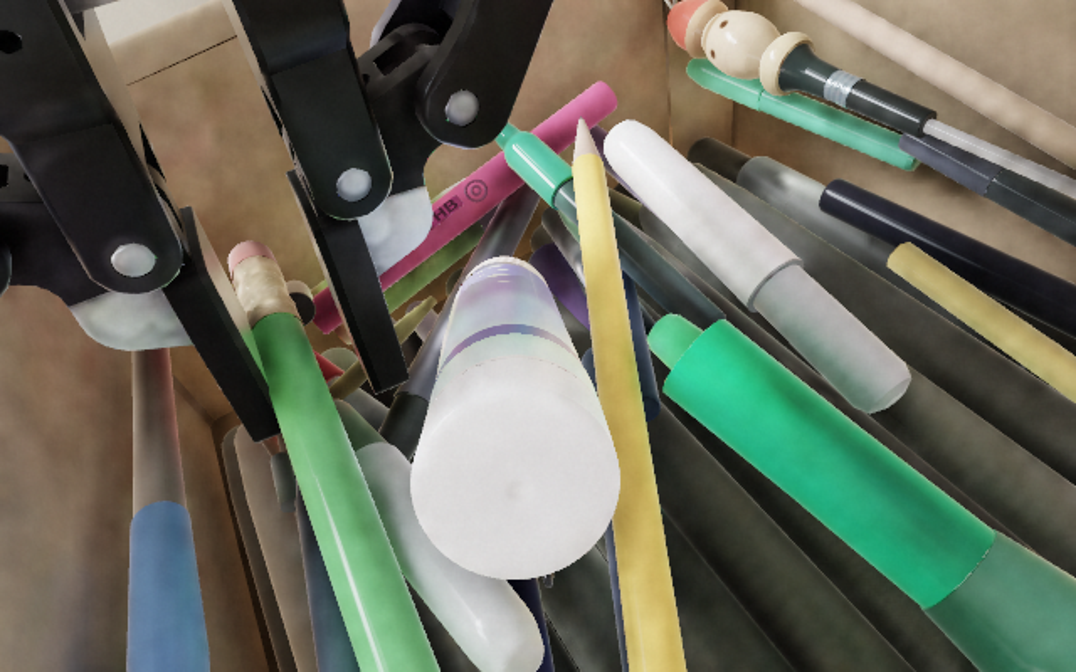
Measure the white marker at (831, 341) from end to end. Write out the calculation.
True size: about 2.9 cm
Edge pixels: (766, 277), (894, 402)
Size in pixels = sqrt((894 - 766)^2 + (402 - 277)^2) = 179 px
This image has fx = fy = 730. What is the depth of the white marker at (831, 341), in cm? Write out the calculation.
Depth = focal length * true size / size in pixels = 730 * 2.9 / 179 = 11.8 cm
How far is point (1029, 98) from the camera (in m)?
0.151
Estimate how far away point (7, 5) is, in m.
0.072
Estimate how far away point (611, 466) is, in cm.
7.5
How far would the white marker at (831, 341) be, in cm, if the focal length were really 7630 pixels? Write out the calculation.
Depth = focal length * true size / size in pixels = 7630 * 2.9 / 179 = 123.6 cm
